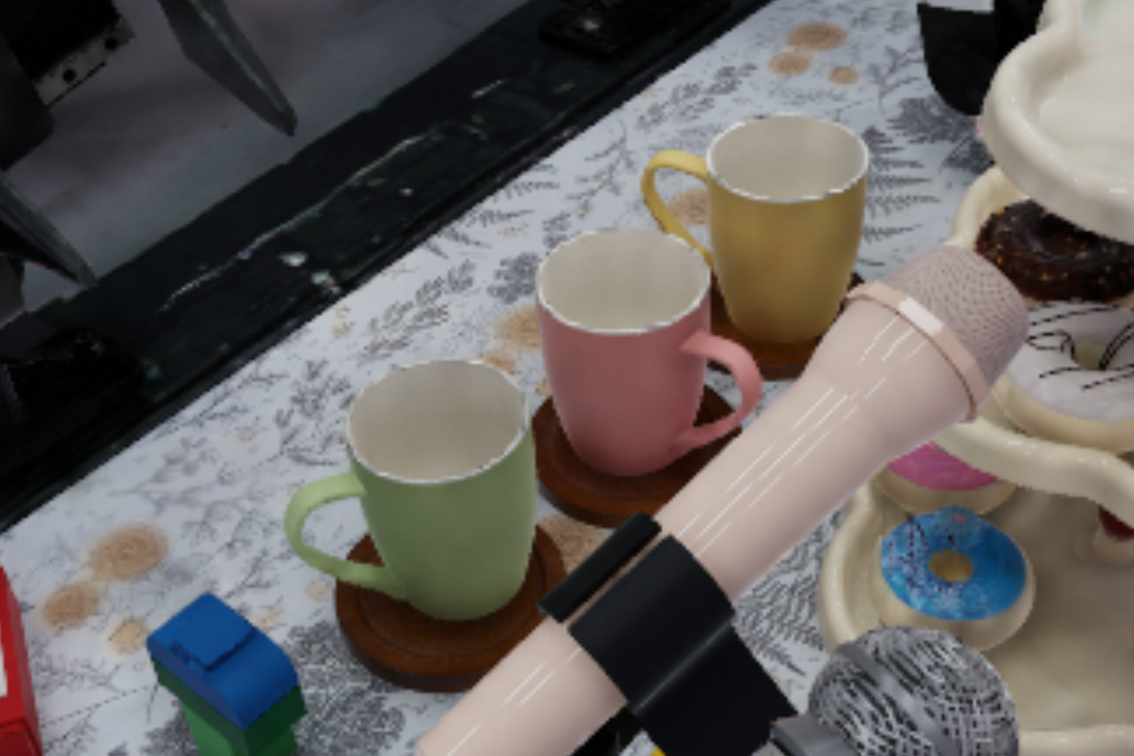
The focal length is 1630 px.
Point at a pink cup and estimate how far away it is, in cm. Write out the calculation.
Pixel: (603, 393)
Edges: (578, 234), (686, 450)
Apparent span = √((686 - 578)² + (450 - 234)²) = 241 px
True span ≈ 11.8 cm
Distance from the camera = focal length · true span / apparent span = 1630 · 11.8 / 241 = 79.8 cm
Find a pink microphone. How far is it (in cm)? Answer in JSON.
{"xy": [925, 351], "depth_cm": 45.4}
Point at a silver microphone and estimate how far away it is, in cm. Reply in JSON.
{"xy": [880, 743], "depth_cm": 35.9}
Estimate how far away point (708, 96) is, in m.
1.091
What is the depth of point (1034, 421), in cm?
61.2
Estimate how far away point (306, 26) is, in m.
1.243
